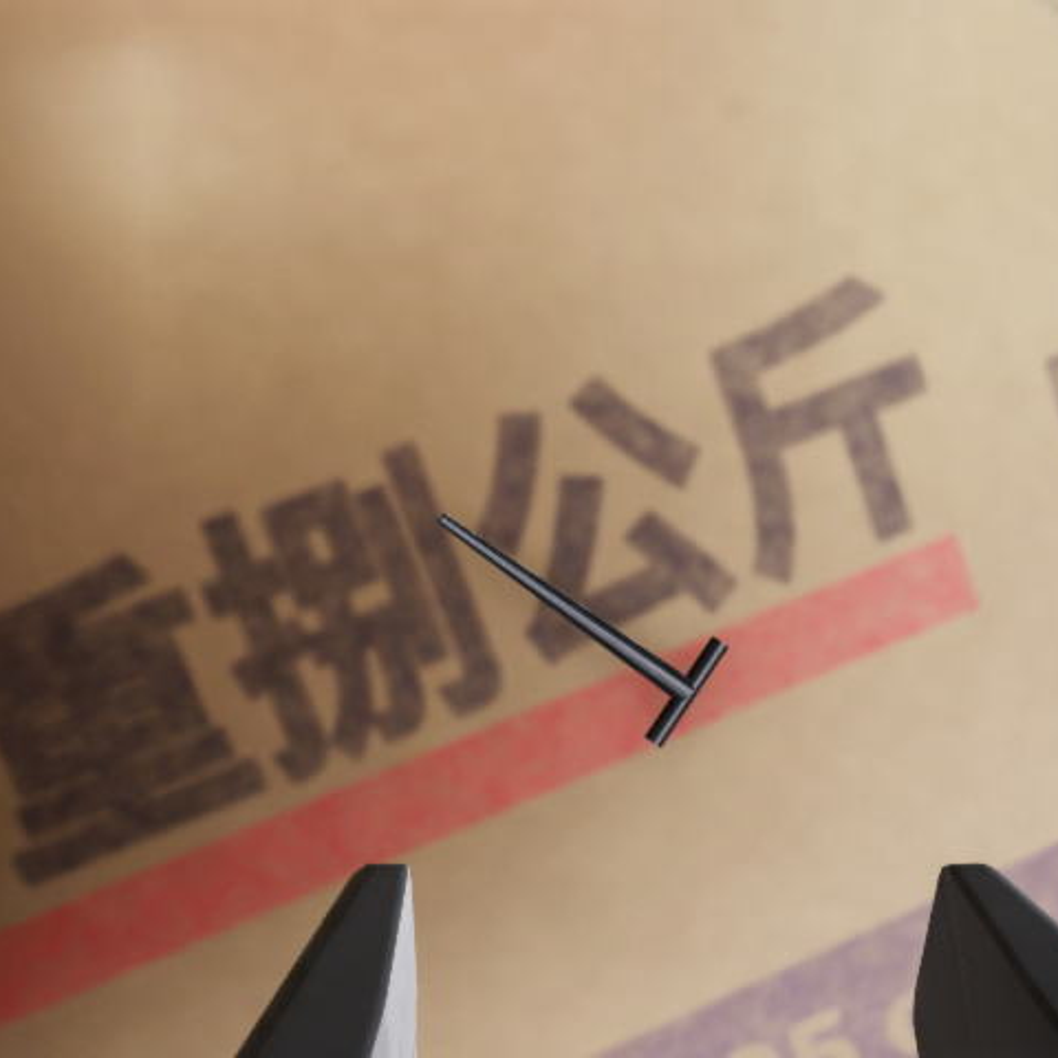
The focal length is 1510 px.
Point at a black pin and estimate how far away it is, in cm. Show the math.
Pixel: (684, 688)
Opposite edges: (461, 541), (693, 697)
Span in the image = √((693 − 461)² + (697 − 541)²) = 280 px
True span ≈ 6.4 cm
Depth = focal length × true span / span in the image = 1510 × 6.4 / 280 = 34.5 cm
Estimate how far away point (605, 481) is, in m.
0.343
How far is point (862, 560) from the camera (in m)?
0.356
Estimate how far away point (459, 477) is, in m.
0.337
